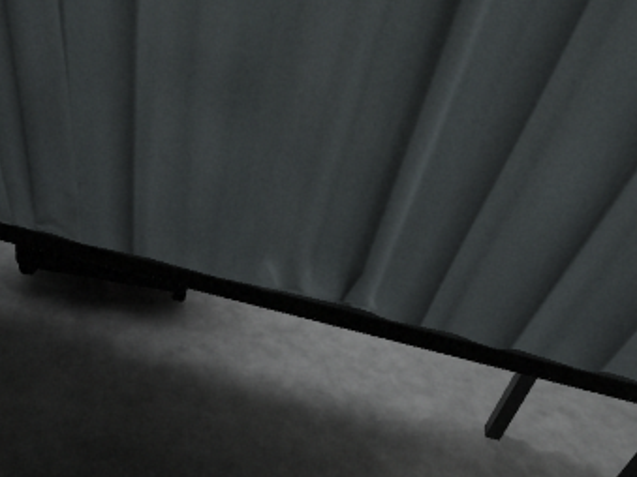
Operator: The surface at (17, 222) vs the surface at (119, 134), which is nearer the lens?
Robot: the surface at (119, 134)
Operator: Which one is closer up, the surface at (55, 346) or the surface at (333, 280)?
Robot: the surface at (333, 280)
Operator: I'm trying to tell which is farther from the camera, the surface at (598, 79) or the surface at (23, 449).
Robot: the surface at (23, 449)
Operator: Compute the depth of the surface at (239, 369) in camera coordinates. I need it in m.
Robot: ~2.057 meters
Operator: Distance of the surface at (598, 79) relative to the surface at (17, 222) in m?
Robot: ~0.844 meters
